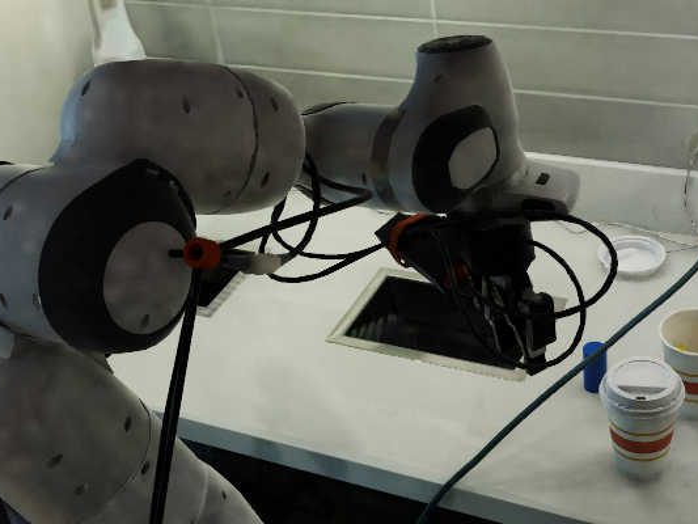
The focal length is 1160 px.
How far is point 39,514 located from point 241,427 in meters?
0.741

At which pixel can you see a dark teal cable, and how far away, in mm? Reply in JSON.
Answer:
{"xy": [554, 387], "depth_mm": 1345}

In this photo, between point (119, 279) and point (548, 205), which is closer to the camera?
point (119, 279)

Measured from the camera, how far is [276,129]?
0.816 metres

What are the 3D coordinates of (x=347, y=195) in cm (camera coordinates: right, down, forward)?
(-0.1, -6.0, 105.1)

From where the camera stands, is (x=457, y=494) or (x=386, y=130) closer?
(x=386, y=130)

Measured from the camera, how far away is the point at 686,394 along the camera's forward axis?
1.367 meters

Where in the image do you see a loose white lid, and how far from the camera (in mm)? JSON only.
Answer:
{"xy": [650, 256], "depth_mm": 1680}

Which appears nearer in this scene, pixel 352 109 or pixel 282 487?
pixel 352 109

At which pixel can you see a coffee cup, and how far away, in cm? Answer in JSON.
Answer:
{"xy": [652, 438], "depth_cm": 127.7}

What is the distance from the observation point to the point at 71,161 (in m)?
0.740

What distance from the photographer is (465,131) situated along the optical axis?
99.3 centimetres

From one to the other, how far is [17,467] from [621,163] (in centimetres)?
119.2

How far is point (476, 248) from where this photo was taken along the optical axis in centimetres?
112.3

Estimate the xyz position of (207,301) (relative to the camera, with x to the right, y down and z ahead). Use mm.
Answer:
(-246, 69, 2005)

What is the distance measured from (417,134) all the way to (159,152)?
302 mm

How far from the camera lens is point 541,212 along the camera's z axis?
1055 mm

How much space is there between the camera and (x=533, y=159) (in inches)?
69.09

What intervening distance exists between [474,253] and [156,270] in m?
0.510

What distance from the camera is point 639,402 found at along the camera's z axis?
124.9 centimetres
